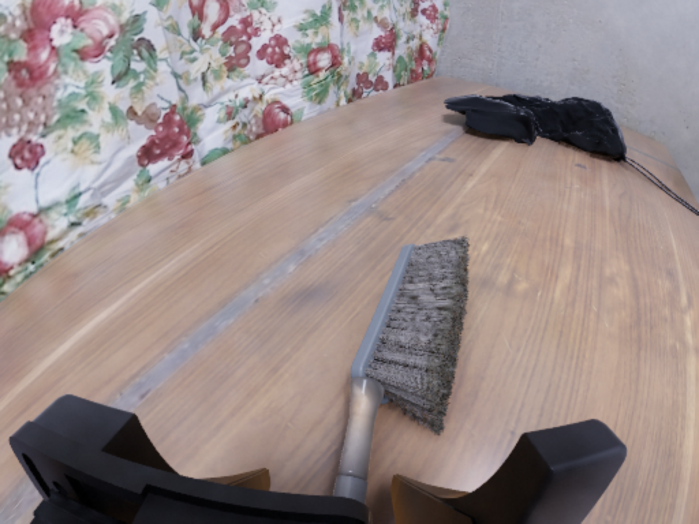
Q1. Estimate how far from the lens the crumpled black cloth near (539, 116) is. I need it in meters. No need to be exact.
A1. 0.52 meters

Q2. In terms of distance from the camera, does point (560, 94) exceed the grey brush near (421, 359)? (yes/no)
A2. yes

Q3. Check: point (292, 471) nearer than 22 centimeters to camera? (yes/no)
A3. yes

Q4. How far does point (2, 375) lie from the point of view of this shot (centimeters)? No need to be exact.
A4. 18 centimeters

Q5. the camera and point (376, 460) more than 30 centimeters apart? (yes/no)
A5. no

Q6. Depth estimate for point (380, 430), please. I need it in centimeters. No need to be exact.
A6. 17 centimeters

